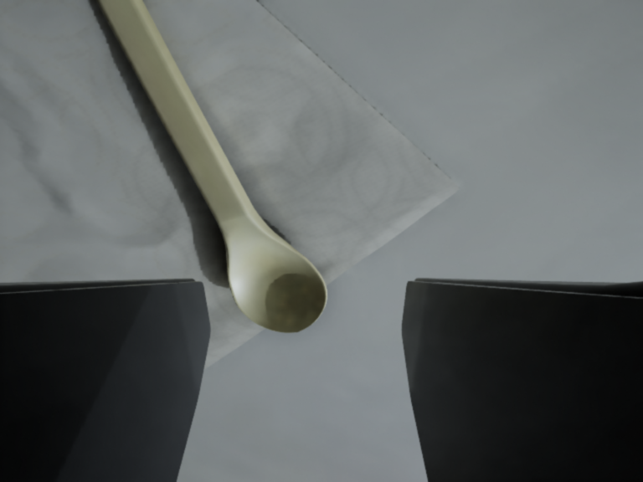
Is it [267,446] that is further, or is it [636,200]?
[267,446]

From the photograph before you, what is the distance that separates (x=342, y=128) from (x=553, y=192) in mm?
82

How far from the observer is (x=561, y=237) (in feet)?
0.755

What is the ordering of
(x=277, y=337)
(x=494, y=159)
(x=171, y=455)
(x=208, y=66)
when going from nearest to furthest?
(x=171, y=455) → (x=208, y=66) → (x=494, y=159) → (x=277, y=337)

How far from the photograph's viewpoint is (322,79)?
180 mm

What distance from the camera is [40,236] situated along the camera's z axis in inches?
8.59

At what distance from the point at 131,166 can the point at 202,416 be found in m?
0.154

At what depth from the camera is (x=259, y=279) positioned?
0.233 m

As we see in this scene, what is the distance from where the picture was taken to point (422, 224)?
22.3 cm

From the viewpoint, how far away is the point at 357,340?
0.878 ft

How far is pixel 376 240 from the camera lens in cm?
22.4

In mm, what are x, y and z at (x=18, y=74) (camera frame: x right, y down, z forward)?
(-88, -49, 176)

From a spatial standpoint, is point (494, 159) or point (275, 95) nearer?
point (275, 95)

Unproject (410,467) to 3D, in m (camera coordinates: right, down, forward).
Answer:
(0.051, 0.130, 0.347)

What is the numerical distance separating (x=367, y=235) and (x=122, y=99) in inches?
3.77

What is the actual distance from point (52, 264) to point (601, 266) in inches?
8.42

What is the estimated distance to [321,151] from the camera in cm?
19.7
